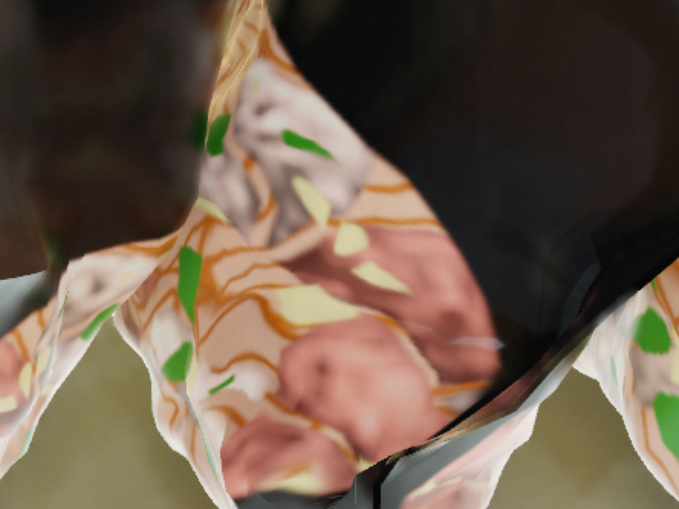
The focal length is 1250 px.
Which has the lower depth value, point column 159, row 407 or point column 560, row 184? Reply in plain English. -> Pretty sure it's point column 560, row 184.
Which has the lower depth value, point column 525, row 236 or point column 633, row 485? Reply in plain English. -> Pretty sure it's point column 525, row 236.
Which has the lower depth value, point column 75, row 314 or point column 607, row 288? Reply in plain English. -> Pretty sure it's point column 607, row 288.
